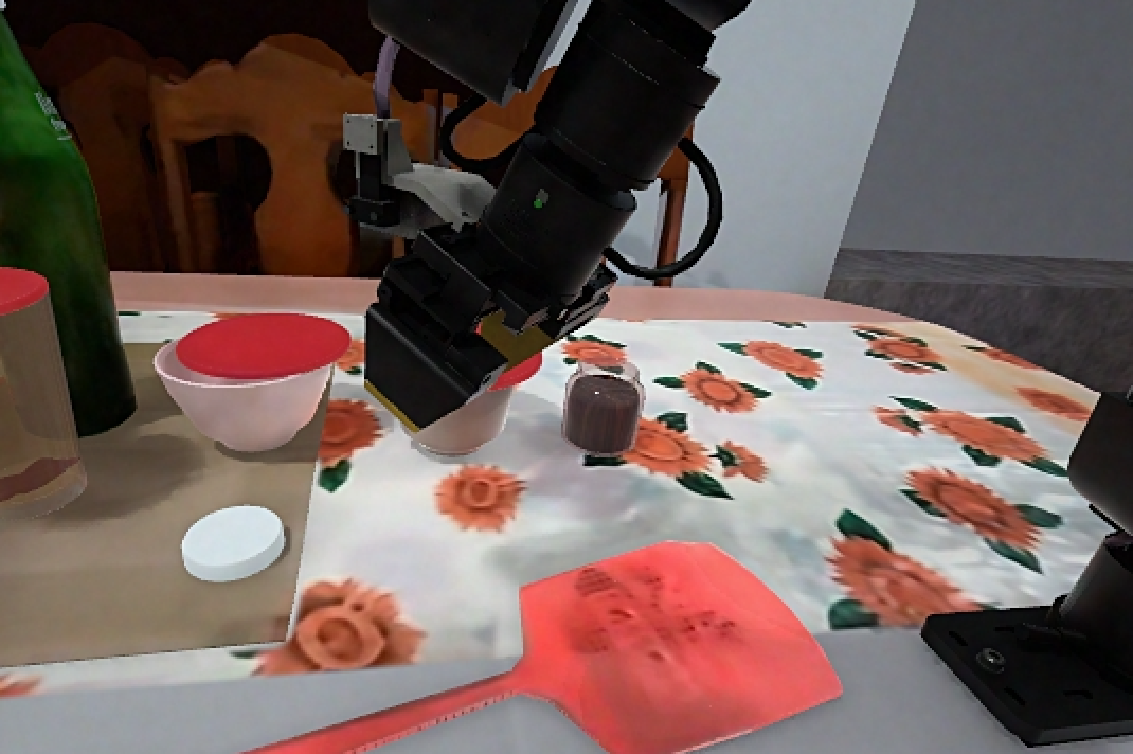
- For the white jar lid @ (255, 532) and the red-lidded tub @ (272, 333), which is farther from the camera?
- the red-lidded tub
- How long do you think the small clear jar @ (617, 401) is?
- 89 millimetres
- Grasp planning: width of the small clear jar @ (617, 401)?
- 64 millimetres
